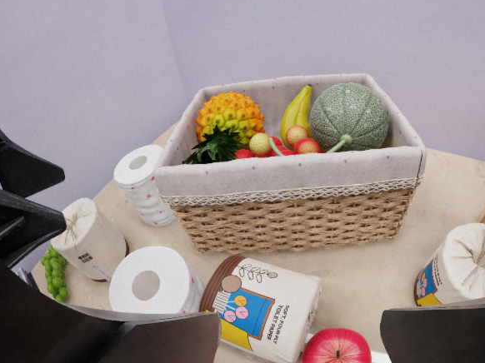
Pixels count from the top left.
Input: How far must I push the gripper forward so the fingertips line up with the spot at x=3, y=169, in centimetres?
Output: Ignoring sideways offset, the spot at x=3, y=169 is ahead of the fingertips along the tool axis by 5.5 cm.
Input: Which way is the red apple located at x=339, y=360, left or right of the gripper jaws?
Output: The red apple located at x=339, y=360 lies to the gripper's right.
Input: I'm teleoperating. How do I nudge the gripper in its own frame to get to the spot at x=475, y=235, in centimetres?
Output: The fingertips will meet the spot at x=475, y=235 after a gripper-frame move of 23.4 cm to the right, 6.1 cm down and 13.6 cm forward.
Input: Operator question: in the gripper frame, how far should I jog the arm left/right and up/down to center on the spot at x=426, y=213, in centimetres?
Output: The alignment correction needed for the spot at x=426, y=213 in the gripper's frame is 26.2 cm to the right and 9.7 cm down.
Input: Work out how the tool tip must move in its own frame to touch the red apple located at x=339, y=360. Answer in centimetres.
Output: The TCP reaches the red apple located at x=339, y=360 after a tool-frame translation of 5.5 cm to the right, 17.0 cm down and 8.1 cm forward.
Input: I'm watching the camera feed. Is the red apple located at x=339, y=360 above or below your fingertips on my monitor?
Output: The red apple located at x=339, y=360 appears below the fingertips in the photo.
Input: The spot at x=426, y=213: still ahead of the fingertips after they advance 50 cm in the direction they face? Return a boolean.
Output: False
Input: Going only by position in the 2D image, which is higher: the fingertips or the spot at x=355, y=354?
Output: The fingertips are higher in the 2D image.
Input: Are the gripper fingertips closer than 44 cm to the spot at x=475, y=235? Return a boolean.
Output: True
